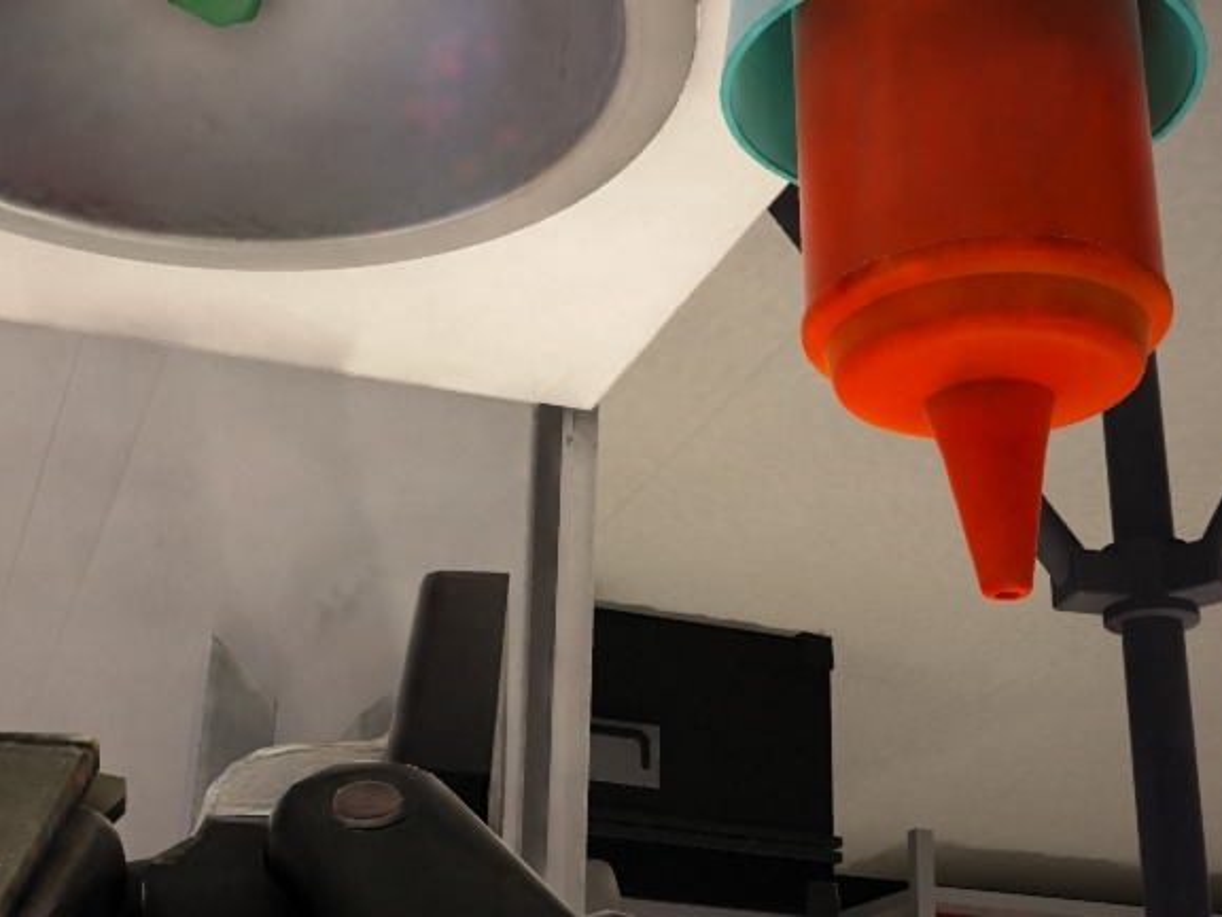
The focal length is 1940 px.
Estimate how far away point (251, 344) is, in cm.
42.1
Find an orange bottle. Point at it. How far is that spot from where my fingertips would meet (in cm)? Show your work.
Where the fingertips would meet: pixel (874, 656), depth: about 16.8 cm
Orange bottle: pixel (1051, 289), depth: about 17.3 cm
Forward = object depth - fingertip depth = 17.3 - 16.8 = 0.5 cm
Right of the fingertips: about 1.7 cm
Down from the fingertips: about -3.2 cm
Straight-line distance = sqrt(forward^2 + right^2 + down^2) = sqrt(0.5^2 + 1.7^2 + (-3.2)^2) = 3.7 cm
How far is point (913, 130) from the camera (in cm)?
18.0
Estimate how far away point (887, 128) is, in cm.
18.2
